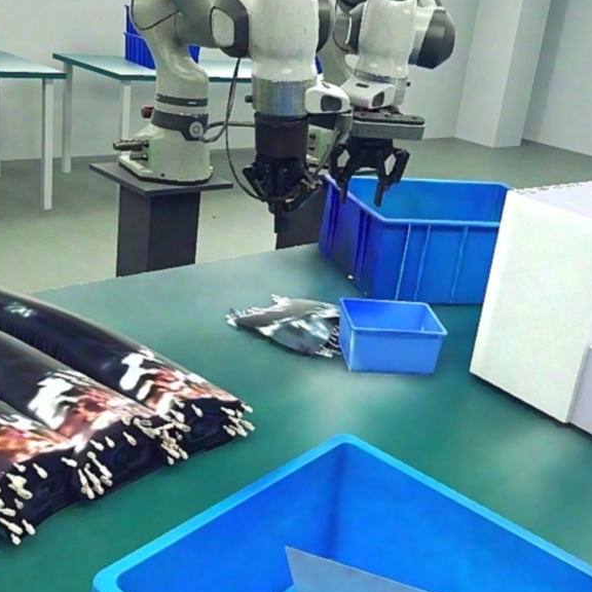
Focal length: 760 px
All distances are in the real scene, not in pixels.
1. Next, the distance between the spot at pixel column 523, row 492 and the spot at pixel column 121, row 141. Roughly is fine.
Around 1.1 m, point to point.
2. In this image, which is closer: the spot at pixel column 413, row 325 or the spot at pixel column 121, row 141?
The spot at pixel column 413, row 325 is closest.
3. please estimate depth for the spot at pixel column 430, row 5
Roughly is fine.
Depth: 1.3 m.
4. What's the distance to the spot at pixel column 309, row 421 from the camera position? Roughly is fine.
Close to 1.0 m.
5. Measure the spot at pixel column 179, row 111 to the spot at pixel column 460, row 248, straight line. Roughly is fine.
I'd say 0.7 m.
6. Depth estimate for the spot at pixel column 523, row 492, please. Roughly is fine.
Roughly 0.9 m from the viewpoint.
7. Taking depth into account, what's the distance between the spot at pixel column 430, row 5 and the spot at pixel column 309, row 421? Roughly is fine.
Approximately 0.7 m.
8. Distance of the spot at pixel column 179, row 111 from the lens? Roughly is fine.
Looks like 1.6 m.
